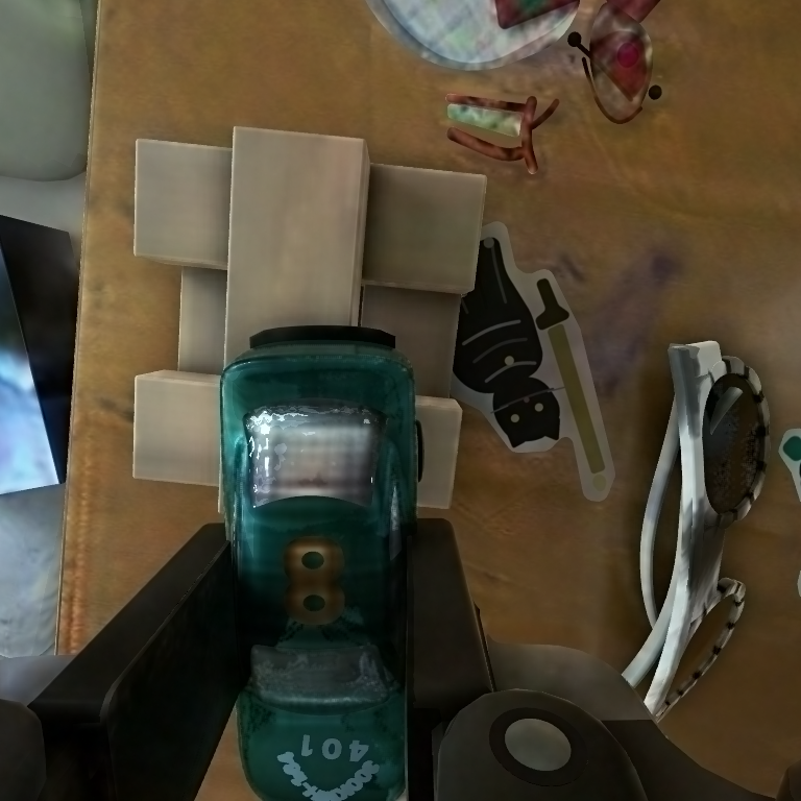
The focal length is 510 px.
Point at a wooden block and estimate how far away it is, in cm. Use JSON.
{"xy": [404, 228], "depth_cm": 10.9}
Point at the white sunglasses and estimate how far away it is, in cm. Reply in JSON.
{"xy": [727, 428], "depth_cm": 13.9}
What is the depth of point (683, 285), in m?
0.155
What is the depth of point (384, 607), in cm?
6.2
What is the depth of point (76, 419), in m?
0.162
